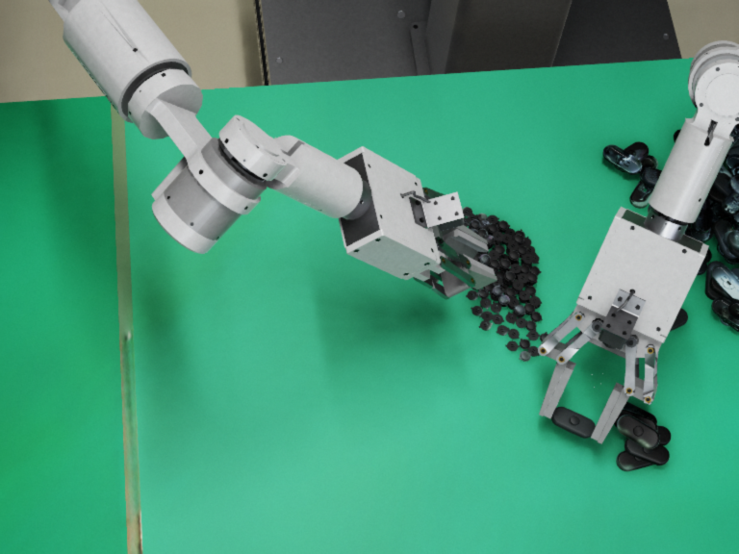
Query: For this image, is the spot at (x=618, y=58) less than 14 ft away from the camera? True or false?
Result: true
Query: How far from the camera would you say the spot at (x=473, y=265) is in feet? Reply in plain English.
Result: Its depth is about 5.1 ft.
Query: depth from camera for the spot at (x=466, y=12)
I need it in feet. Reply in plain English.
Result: I'd say 6.4 ft.
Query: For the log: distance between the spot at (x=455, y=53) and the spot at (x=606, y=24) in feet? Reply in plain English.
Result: I'd say 1.1 ft.
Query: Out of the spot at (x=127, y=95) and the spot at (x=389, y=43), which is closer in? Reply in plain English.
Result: That's the spot at (x=127, y=95).
